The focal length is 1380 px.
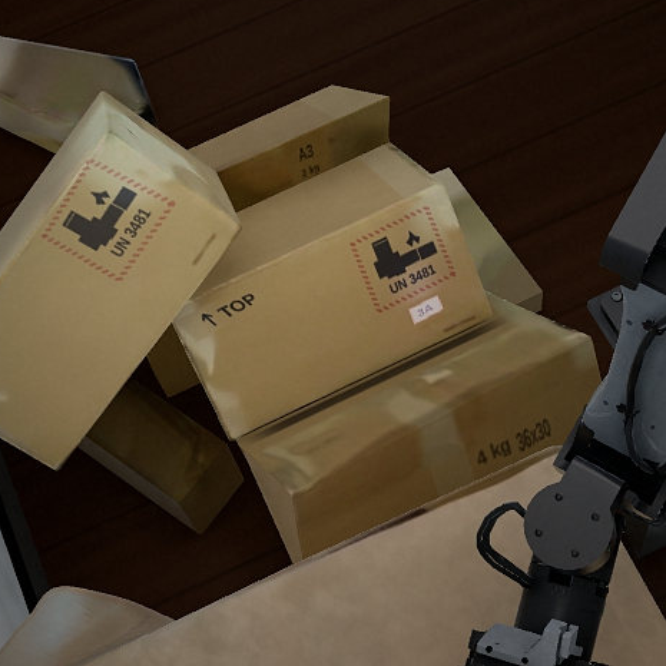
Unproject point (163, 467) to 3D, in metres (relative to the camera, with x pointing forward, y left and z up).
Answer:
(1.531, 0.187, -0.149)

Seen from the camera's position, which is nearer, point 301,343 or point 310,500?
point 310,500

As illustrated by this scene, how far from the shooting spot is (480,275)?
1.672m

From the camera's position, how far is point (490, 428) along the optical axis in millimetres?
1358

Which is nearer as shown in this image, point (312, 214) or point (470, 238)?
point (312, 214)

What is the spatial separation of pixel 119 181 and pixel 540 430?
1.581 ft

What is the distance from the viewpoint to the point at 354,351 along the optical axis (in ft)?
4.770

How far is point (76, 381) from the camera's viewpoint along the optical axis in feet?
4.477

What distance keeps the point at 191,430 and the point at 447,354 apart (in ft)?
1.015

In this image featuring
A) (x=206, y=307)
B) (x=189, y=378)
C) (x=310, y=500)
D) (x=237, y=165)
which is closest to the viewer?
(x=310, y=500)

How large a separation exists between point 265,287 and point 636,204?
0.666 metres

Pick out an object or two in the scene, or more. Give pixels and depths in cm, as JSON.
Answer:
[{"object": "cardboard box", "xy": [254, 174], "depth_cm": 156.4}]

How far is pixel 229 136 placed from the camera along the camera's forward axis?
170.8 centimetres

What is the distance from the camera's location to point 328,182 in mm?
1558

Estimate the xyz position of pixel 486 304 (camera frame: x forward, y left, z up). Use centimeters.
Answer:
(147.0, -16.3, 3.0)

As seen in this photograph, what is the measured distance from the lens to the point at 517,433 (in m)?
1.375

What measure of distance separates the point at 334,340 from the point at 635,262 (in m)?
0.682

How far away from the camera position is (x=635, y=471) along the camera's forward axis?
953mm
